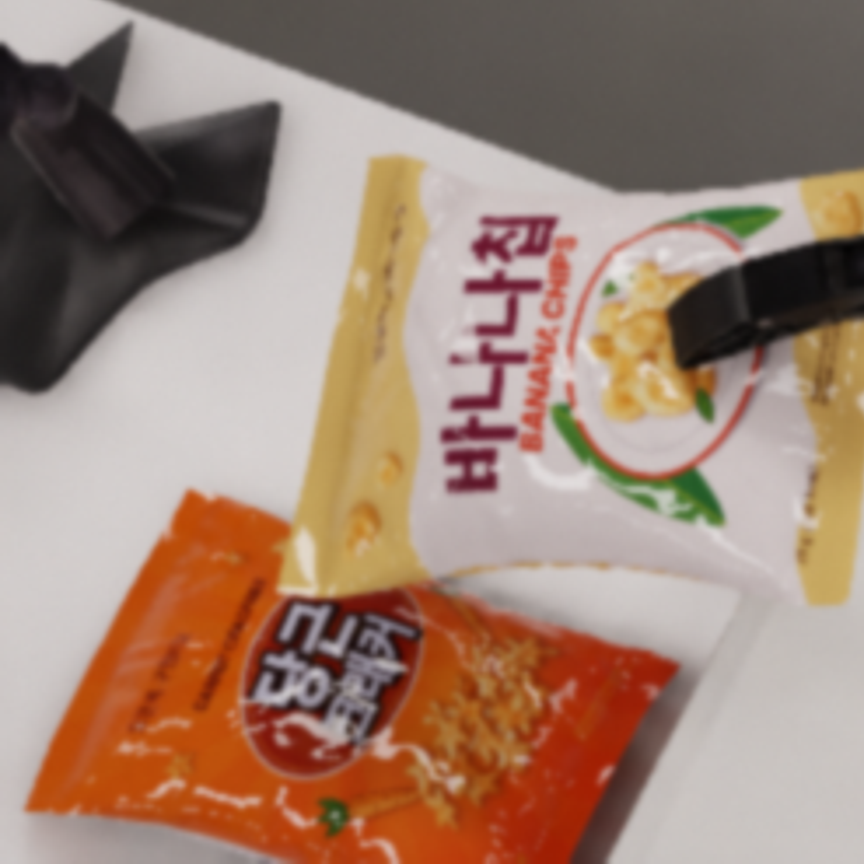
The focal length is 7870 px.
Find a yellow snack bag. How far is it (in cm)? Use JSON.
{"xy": [508, 400], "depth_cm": 306.0}
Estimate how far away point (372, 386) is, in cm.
310.4
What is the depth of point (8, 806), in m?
3.166
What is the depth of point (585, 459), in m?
3.046
